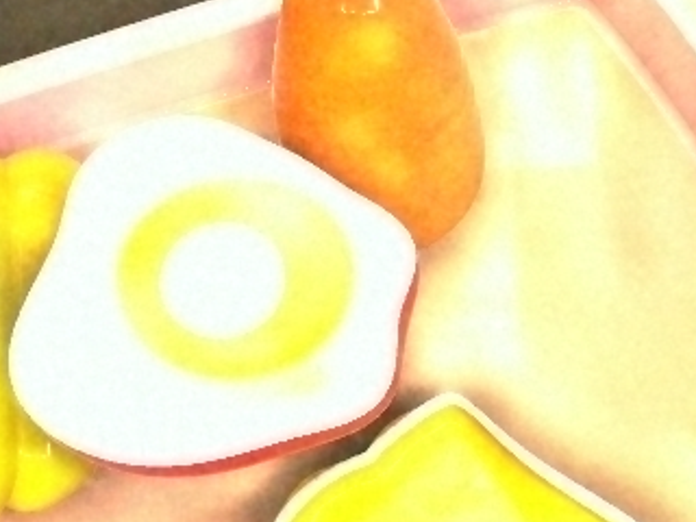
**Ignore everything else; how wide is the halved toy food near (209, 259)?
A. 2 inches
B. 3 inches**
A. 2 inches

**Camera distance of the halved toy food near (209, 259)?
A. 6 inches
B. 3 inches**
A. 6 inches

